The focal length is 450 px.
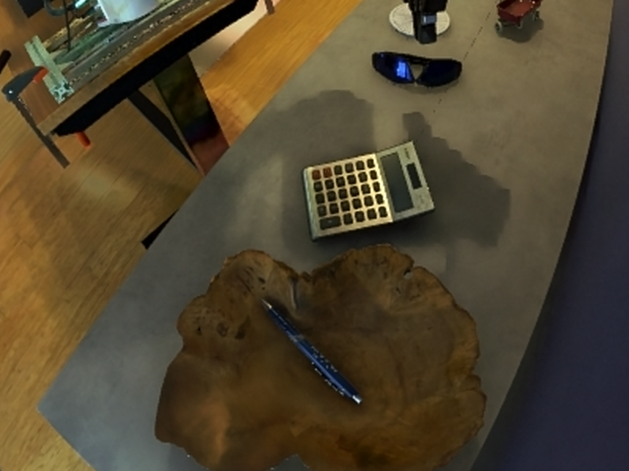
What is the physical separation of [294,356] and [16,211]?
5.477 feet

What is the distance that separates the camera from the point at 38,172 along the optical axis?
1.66 metres

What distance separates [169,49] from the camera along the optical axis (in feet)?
2.78

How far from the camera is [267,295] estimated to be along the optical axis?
0.46 metres

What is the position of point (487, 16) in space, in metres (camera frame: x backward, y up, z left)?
(-0.677, 0.378, -0.304)

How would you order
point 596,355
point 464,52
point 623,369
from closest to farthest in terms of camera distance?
1. point 623,369
2. point 596,355
3. point 464,52

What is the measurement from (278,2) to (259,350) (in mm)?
1982

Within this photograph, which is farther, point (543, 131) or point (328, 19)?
point (328, 19)

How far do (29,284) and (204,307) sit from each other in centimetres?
134.9

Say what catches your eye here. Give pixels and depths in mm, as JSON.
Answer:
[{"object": "brown wooden dish", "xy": [412, 339], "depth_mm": 429}, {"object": "blue pen", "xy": [336, 383], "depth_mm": 420}, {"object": "red toy", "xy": [522, 5], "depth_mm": 649}, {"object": "grey calculator", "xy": [369, 178], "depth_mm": 530}, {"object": "black sunglasses", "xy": [390, 68], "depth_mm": 606}]

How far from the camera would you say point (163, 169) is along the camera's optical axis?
157.4cm

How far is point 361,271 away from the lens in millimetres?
453

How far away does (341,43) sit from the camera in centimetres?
67.6

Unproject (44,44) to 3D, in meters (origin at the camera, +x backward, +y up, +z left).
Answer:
(-0.817, 0.411, 0.611)

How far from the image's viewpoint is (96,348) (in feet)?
1.59

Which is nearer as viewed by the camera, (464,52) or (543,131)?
(543,131)

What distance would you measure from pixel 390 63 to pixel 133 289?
1.515ft

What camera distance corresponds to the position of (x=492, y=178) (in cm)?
52.8
